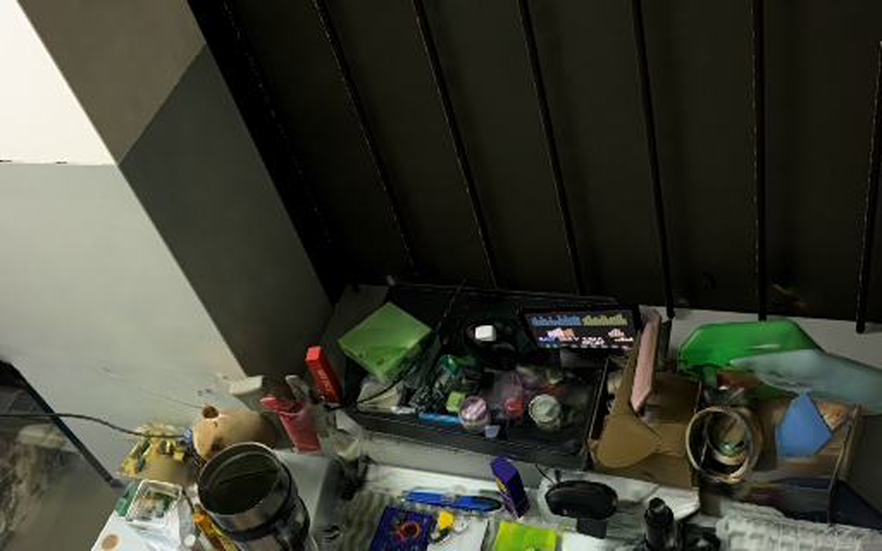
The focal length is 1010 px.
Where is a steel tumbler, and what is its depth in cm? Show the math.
Pixel: (259, 517)
Edges: (215, 527), (296, 487)
Size in the image = sqrt((296 - 215)^2 + (527 - 487)^2) = 90 px
True size: about 10.3 cm
Depth = focal length * true size / size in the image = 1010 * 10.3 / 90 = 115.6 cm
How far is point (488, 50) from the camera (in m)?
1.141
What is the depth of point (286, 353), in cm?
140.1
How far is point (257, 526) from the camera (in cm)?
116.6
